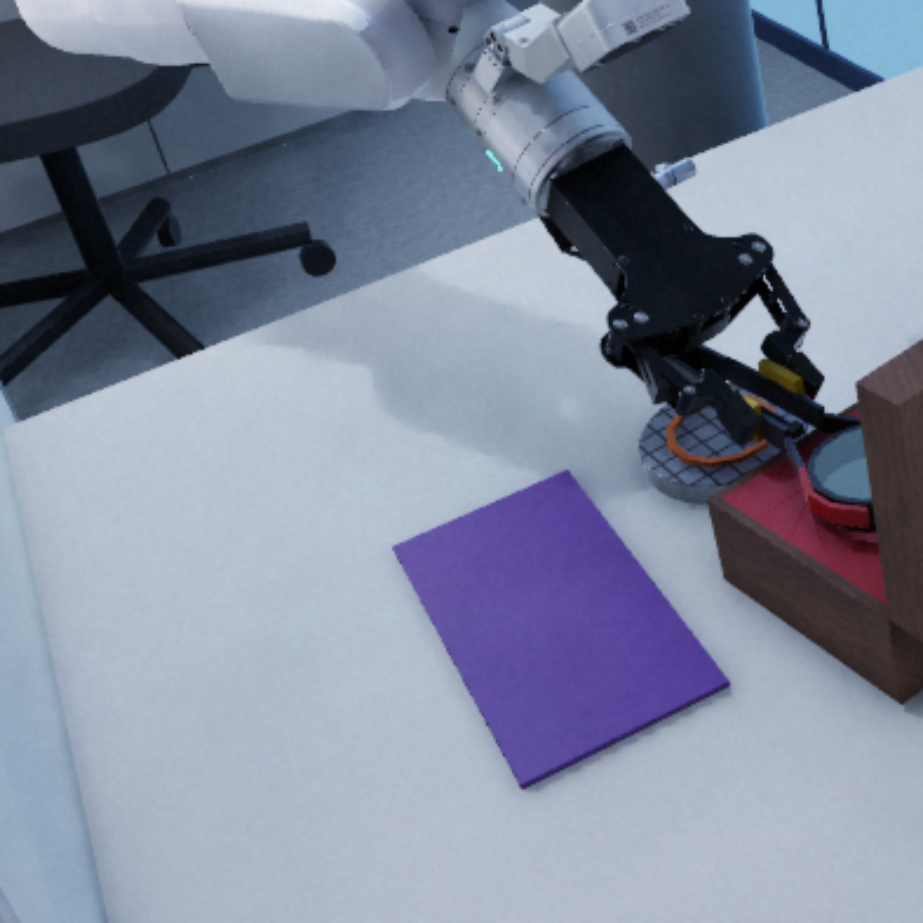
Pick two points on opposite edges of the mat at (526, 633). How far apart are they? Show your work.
Actual size ≈ 9.4 cm
Opposite edges: (458, 671), (645, 570)
Size in pixels = √((645 − 458)² + (671 − 570)²) = 213 px
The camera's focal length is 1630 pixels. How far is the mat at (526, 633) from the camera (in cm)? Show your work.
Depth = focal length × actual size ÷ size in pixels = 1630 × 9.4 ÷ 213 = 71.9 cm
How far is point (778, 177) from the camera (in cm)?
104.8
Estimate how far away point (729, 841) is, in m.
0.60
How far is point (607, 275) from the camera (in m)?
0.75
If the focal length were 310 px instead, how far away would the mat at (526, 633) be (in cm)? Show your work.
Depth = focal length × actual size ÷ size in pixels = 310 × 9.4 ÷ 213 = 13.7 cm
